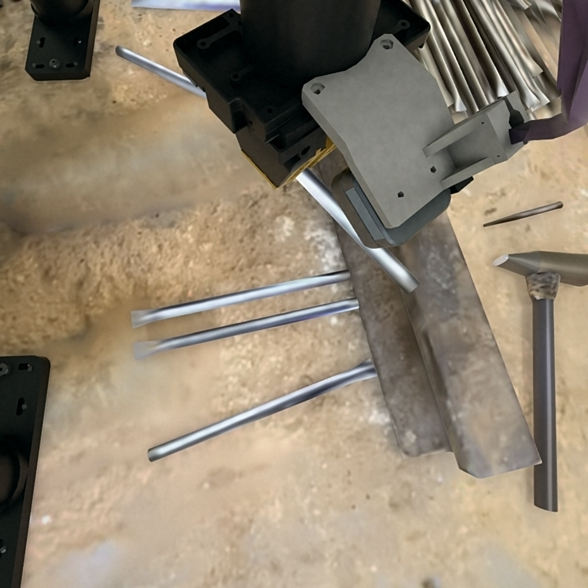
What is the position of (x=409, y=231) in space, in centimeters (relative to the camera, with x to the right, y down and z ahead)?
(5.2, -2.8, 15.4)

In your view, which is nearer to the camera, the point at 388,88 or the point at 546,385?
the point at 388,88

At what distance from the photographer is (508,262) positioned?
32.8 cm

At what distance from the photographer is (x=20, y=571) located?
280mm

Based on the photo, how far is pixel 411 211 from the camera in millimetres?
144

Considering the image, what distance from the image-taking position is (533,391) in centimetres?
31.1

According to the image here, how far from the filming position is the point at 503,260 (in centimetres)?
33.0

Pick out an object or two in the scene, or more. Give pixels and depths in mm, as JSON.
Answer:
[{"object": "dark handled steel hammer", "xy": [533, 267], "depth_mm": 323}]

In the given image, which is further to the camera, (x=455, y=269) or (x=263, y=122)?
(x=455, y=269)

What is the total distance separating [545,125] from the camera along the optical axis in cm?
10.7

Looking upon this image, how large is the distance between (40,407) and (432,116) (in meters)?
0.374

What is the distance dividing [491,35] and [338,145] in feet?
1.408

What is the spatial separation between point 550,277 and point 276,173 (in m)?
0.282

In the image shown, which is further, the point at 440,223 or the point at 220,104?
the point at 440,223

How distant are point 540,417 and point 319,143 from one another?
0.986 feet

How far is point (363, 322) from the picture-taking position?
1.084ft

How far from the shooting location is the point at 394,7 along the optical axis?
0.545 ft

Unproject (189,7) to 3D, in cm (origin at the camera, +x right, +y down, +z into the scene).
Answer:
(-13.2, -35.9, 42.9)
